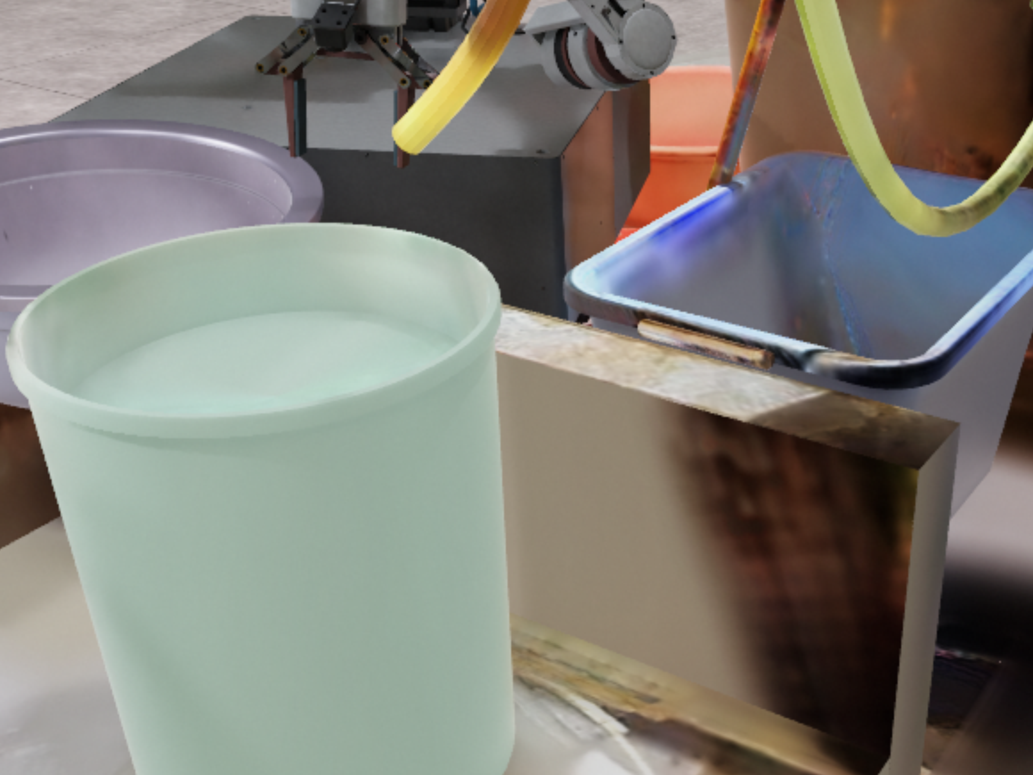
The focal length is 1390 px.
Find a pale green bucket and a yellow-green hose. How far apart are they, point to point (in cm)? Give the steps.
Pale green bucket: pixel (278, 499), depth: about 78.6 cm
Yellow-green hose: pixel (870, 150), depth: about 80.7 cm
Gap across the image: about 39.3 cm
Depth gap = 80.7 - 78.6 = 2.1 cm
Distance = sqrt(gap across the image^2 + depth gap^2) = sqrt(39.3^2 + 2.1^2) = 39.4 cm
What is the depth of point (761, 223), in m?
1.575
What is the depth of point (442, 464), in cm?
84.4
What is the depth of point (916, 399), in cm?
118.8
